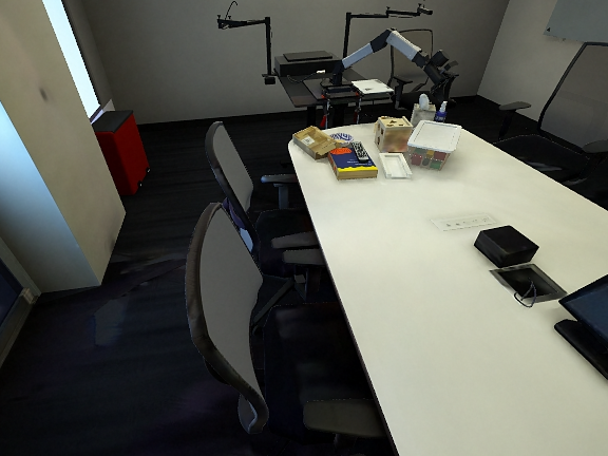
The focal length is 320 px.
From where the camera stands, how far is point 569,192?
1.491m

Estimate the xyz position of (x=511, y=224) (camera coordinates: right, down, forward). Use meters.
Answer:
(0.774, -0.015, 1.304)

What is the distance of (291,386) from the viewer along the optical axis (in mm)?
1046

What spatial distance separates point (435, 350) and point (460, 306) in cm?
18.6

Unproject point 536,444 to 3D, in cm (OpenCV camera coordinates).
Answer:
(47.2, 44.6, 71.4)

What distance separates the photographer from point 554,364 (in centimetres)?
85.9

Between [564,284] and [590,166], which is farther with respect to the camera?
[590,166]

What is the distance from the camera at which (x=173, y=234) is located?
92.09 inches

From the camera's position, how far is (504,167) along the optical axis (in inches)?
65.44

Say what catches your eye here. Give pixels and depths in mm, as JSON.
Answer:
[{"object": "office chair", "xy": [596, 114], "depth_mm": 2045}, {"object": "brown cardboard package", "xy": [310, 136], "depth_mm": 1782}]

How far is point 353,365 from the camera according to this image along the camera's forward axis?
1.117 m

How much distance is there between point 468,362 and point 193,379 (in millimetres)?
1217

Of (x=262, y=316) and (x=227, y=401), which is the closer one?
(x=227, y=401)

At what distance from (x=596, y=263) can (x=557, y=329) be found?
38.7cm

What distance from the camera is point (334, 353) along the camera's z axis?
114.7 centimetres

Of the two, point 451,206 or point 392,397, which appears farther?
point 451,206

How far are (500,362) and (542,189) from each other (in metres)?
0.983

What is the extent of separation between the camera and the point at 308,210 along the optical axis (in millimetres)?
1343
